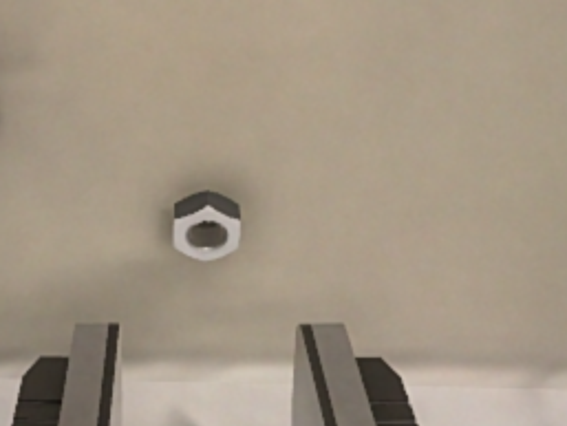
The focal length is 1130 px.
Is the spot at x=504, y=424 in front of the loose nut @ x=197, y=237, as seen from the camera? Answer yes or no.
no
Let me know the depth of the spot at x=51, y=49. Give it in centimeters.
I'd estimate 18.4 centimeters.
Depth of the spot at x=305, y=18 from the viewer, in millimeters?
Maybe 184 millimeters.
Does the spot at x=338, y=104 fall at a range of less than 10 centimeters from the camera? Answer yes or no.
no
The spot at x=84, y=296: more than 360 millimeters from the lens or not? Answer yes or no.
no
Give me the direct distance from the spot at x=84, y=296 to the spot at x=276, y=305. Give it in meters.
approx 0.038 meters
